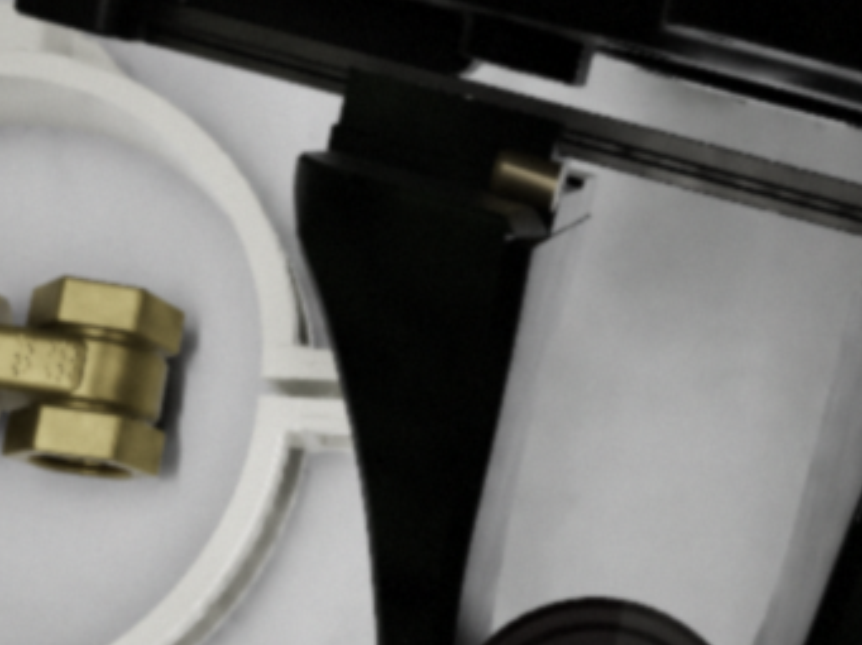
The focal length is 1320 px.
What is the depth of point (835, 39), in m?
0.092
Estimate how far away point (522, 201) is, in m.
0.122
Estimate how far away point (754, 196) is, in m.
0.131
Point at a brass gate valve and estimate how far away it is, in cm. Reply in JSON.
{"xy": [94, 360], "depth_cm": 22.6}
